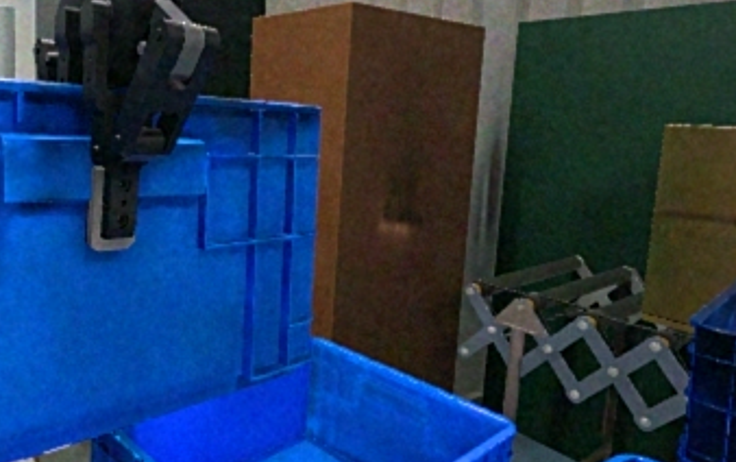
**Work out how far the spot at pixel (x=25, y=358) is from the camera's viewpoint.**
0.22 meters.

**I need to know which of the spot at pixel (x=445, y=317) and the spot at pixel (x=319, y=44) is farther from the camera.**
The spot at pixel (x=445, y=317).

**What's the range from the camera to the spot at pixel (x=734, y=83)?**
1.66 meters.

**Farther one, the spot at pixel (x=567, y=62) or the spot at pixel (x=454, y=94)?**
The spot at pixel (x=567, y=62).

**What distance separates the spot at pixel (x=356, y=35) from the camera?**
1.23 meters.

